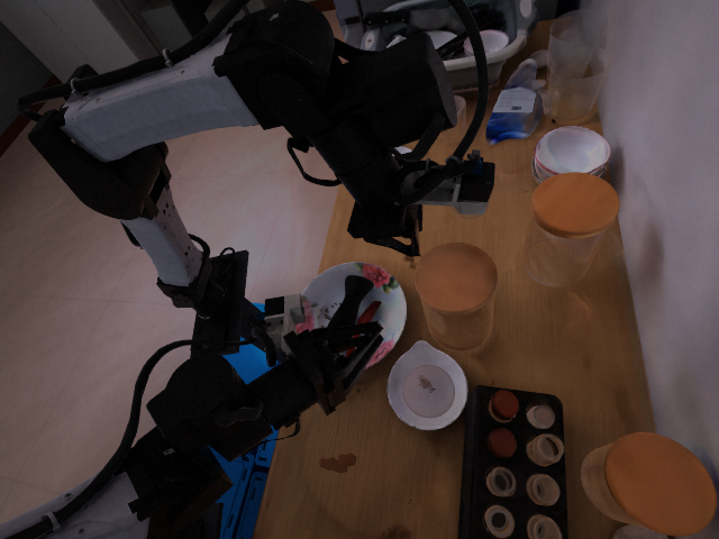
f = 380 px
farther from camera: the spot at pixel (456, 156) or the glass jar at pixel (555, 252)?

Between the spot at pixel (456, 156) and the glass jar at pixel (555, 252), the one lying at greater depth is the glass jar at pixel (555, 252).

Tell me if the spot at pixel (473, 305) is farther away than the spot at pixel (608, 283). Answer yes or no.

No.

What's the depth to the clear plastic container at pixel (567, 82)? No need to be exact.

The clear plastic container at pixel (567, 82) lies at roughly 69 centimetres from the camera.

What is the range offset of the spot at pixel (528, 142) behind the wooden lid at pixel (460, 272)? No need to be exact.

Along the viewing axis, the spot at pixel (528, 142) lies beyond the wooden lid at pixel (460, 272) by 28 centimetres.

